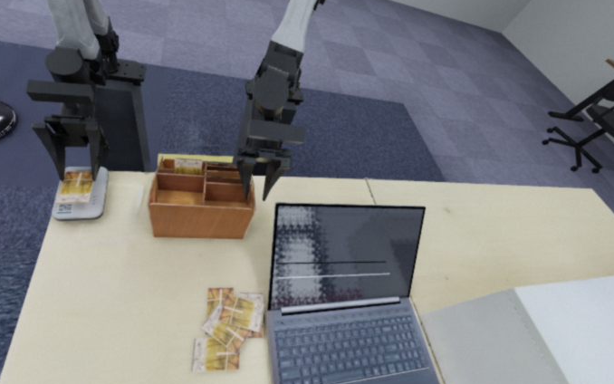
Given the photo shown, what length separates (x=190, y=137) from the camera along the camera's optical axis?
1667 millimetres

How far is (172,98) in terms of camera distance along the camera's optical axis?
1.78m

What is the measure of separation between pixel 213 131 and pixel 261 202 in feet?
3.96

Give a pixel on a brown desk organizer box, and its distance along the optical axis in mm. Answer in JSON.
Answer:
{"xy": [193, 195], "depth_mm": 597}

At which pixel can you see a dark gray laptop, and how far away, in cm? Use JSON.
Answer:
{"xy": [335, 289], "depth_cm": 63.9}

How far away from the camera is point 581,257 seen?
3.583 feet

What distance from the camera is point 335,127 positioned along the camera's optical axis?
2.21 meters

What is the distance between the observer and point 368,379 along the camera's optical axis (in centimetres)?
59.1

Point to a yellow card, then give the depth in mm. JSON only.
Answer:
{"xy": [71, 191], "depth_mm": 521}

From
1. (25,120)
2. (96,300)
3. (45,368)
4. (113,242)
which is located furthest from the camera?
(25,120)

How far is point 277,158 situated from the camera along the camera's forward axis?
19.21 inches

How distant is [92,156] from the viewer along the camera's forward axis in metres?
0.53

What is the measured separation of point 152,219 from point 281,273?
27.3cm

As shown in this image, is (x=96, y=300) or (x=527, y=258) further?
(x=527, y=258)

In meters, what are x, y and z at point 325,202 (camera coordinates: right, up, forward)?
(0.045, -0.026, 0.809)

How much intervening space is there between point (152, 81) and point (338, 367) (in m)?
1.97

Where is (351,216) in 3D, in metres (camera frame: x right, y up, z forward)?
(0.088, -0.050, 0.609)

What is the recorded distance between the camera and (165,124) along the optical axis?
1.65 meters

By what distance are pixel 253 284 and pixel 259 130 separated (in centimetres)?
35.3

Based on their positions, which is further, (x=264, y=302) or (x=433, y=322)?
(x=433, y=322)
